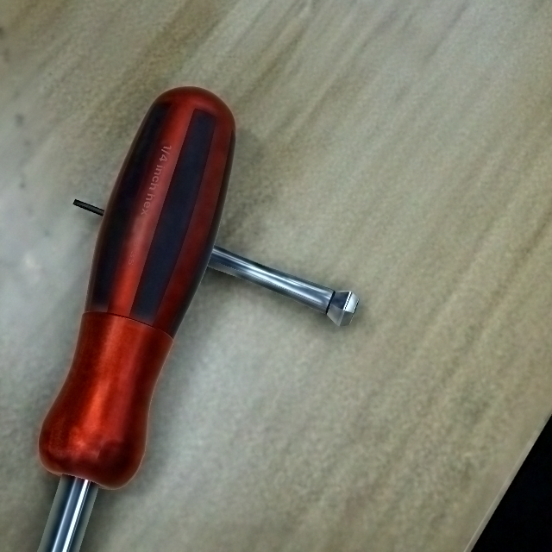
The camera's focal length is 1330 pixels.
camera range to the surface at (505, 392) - 39.3 centimetres.
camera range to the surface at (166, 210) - 36.2 centimetres.
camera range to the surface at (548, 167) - 42.3 centimetres.
